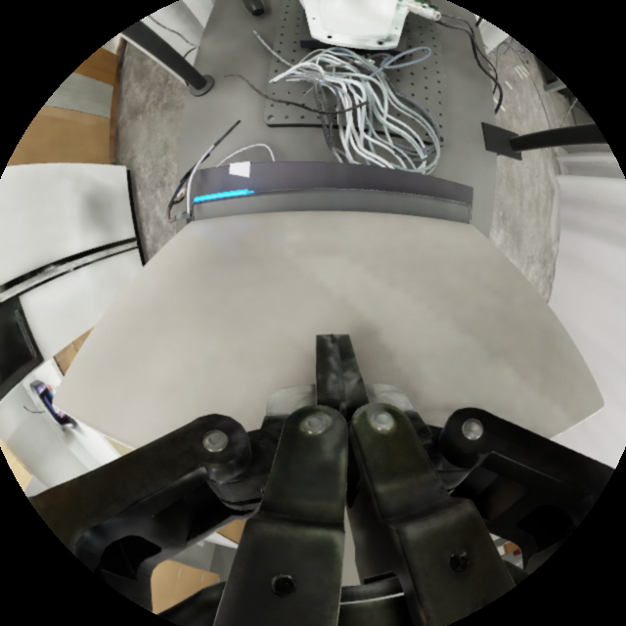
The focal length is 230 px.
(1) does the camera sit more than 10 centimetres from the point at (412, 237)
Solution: Yes
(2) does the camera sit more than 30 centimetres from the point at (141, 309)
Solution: No
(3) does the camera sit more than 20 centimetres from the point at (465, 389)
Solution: No
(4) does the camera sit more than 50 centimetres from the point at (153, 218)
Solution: Yes
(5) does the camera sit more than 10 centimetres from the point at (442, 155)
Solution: Yes
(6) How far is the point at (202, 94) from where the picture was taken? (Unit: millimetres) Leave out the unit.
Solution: 258
